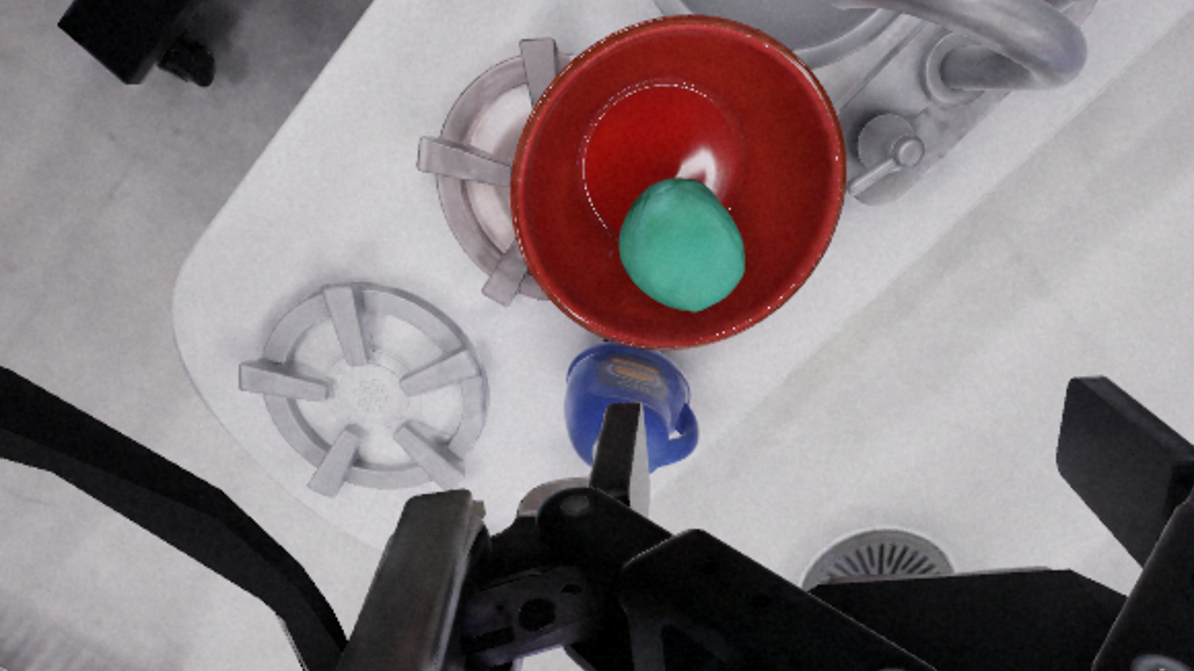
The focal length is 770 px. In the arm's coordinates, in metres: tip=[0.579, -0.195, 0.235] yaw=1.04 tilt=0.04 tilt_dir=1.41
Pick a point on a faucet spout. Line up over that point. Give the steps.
Faucet spout: at (1020, 17)
Going straight down, the gripper lands at: (732, 204)
Gap right in the image ≈ 0.083 m
Gap up in the image ≈ 0.079 m
Image right, in the arm's axes = (cos(yaw), sin(yaw)) = (cos(1.04), sin(1.04)) = (0.506, 0.862)
Image up, in the arm's axes = (-sin(yaw), cos(yaw)) = (-0.862, 0.506)
Move = gap right * image right + gap up * image up = 0.083 * (0.506, 0.862) + 0.079 * (-0.862, 0.506) = (-0.026, 0.112) m
Target = tip + move = (0.579, -0.195) + (-0.026, 0.112) = (0.553, -0.083) m
Distance to move = sqrt((-0.026)^2 + 0.112^2) = 0.115 m
Lined up before moving (within 0.02 m)? 0.115 >= 0.02, so no
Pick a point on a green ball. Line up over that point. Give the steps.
Green ball: at (655, 233)
Going straight down, the gripper lands at: (732, 204)
Gap right in the image ≈ -0.042 m
Gap up in the image ≈ 0.000 m
Image right, in the arm's axes = (cos(yaw), sin(yaw)) = (cos(1.04), sin(1.04)) = (0.506, 0.862)
Image up, in the arm's axes = (-sin(yaw), cos(yaw)) = (-0.862, 0.506)
Move = gap right * image right + gap up * image up = -0.042 * (0.506, 0.862) + 0.000 * (-0.862, 0.506) = (-0.021, -0.036) m
Target = tip + move = (0.579, -0.195) + (-0.021, -0.036) = (0.558, -0.231) m
Distance to move = sqrt((-0.021)^2 + (-0.036)^2) = 0.042 m
Lined up before moving (within 0.02 m)? 0.042 >= 0.02, so no
